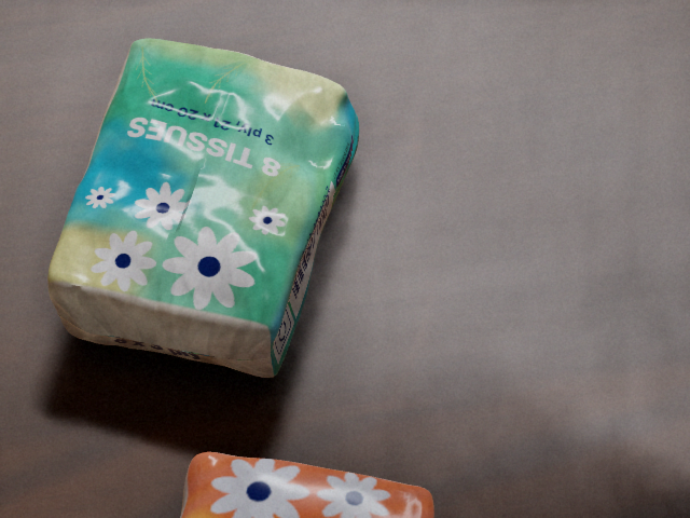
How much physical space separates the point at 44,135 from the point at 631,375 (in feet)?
0.488

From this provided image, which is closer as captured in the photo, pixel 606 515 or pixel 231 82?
pixel 606 515

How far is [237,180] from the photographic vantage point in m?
0.595

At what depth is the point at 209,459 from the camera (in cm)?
55.1

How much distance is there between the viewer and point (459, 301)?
0.608m

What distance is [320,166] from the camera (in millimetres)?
609

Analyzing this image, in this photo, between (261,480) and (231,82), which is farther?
(231,82)

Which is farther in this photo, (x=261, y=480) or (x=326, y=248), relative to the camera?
(x=326, y=248)

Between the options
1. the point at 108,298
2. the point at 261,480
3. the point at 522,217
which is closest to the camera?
the point at 261,480

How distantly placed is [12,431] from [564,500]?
119 mm

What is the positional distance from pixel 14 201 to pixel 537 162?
120mm

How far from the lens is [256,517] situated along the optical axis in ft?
1.773

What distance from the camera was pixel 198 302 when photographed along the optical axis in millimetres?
578

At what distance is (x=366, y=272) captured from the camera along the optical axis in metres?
0.613

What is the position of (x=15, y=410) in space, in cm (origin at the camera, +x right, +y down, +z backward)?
(-7.1, 3.3, -59.0)

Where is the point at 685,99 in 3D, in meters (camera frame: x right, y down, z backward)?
(0.080, -0.037, -0.644)

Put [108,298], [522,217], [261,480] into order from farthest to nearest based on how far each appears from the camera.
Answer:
[522,217], [108,298], [261,480]

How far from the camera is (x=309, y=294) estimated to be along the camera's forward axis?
1.998ft

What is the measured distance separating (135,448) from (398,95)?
4.51 inches

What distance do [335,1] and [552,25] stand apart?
0.053 m

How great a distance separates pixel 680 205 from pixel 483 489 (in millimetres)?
90

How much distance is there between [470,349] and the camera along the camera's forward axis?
23.62 inches

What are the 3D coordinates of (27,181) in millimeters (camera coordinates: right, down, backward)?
(-73, -18, -629)
